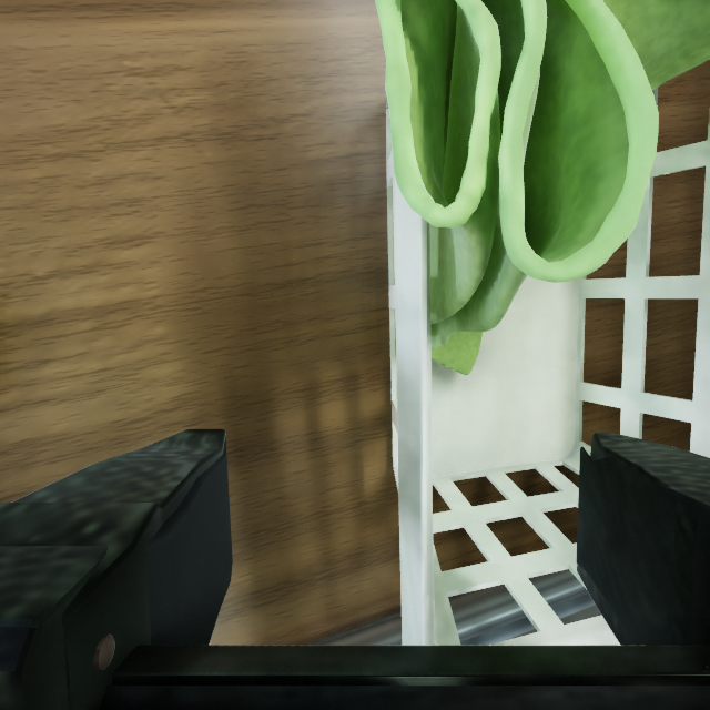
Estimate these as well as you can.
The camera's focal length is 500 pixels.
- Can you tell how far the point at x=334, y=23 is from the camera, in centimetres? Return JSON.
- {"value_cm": 12.4}
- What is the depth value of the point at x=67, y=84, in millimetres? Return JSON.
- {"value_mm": 109}
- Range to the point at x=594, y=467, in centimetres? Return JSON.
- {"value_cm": 7.4}
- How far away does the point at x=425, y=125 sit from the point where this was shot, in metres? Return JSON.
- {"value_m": 0.058}
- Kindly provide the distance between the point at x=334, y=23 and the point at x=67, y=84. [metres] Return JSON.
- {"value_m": 0.064}
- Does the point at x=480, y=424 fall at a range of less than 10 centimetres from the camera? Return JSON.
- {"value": false}
